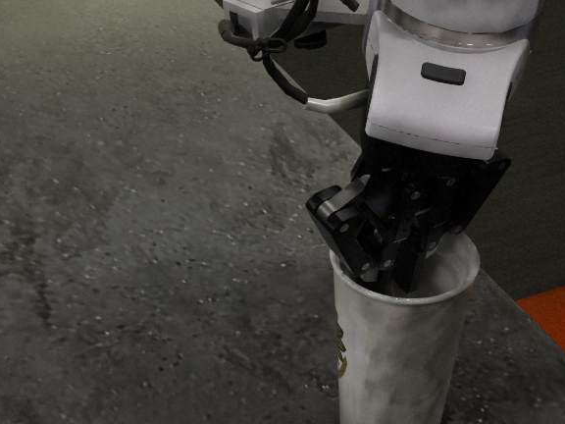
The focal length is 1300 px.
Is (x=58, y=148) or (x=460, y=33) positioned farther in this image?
(x=58, y=148)

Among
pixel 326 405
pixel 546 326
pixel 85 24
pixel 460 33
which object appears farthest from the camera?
pixel 546 326

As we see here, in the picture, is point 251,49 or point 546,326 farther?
point 546,326

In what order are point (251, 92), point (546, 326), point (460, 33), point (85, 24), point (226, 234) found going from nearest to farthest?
point (460, 33) < point (226, 234) < point (251, 92) < point (85, 24) < point (546, 326)

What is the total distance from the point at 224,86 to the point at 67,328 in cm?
37.5

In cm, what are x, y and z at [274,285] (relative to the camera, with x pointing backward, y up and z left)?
(-100.0, -5.6, 0.6)

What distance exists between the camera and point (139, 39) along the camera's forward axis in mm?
1325

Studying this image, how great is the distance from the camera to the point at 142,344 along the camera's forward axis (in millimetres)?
940

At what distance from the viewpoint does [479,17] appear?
0.624m

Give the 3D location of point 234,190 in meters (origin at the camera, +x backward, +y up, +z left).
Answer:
(-1.104, 0.018, 0.040)

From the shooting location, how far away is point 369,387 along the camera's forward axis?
2.647ft

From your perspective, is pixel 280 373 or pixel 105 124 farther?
pixel 105 124

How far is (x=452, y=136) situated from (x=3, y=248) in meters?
0.517

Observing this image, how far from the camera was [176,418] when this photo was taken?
87.9 centimetres

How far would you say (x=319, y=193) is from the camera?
2.393 feet

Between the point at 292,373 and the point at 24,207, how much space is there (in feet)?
0.978

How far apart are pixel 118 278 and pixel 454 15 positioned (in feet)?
1.498

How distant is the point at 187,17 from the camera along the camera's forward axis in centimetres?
136.9

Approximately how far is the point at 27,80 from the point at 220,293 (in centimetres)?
37.9

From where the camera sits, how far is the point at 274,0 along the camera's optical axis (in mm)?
701

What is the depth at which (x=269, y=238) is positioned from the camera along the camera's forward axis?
3.444ft

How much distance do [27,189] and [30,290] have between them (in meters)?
0.137

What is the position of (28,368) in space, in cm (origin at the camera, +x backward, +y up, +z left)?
(-91.7, -11.0, 17.9)
